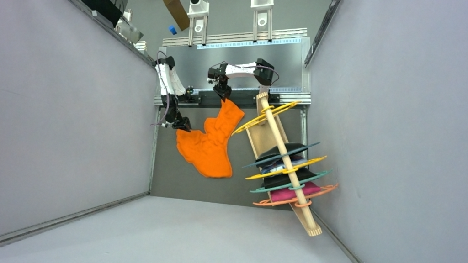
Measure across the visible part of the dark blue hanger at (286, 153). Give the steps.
True span ≈ 36.2 cm
Edge pixels: (243, 168), (320, 142)
Span in the image = √((320 − 243)² + (168 − 142)²) = 81 px
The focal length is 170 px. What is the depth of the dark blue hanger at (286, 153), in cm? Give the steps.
Depth = focal length × true span ÷ span in the image = 170 × 36.2 ÷ 81 = 76.0 cm
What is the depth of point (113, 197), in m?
1.041
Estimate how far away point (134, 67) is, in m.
1.203
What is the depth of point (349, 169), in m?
0.658
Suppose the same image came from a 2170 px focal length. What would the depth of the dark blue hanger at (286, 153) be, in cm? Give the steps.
Depth = focal length × true span ÷ span in the image = 2170 × 36.2 ÷ 81 = 969.8 cm
